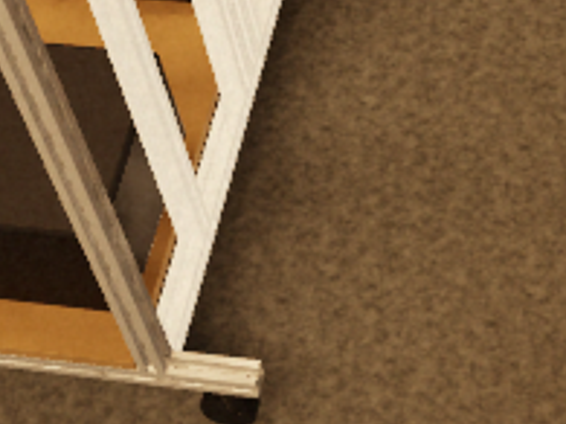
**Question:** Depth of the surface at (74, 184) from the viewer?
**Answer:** 3.8 feet

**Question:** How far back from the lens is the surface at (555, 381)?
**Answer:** 4.6 feet

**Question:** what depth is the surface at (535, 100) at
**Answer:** 5.0 feet

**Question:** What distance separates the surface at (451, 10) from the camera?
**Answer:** 5.2 feet

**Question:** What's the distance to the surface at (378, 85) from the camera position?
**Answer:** 5.1 feet

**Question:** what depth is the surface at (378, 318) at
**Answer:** 4.7 feet

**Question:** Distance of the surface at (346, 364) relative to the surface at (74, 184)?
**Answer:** 1.1 feet

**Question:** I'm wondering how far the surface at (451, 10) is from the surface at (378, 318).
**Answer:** 1.0 feet

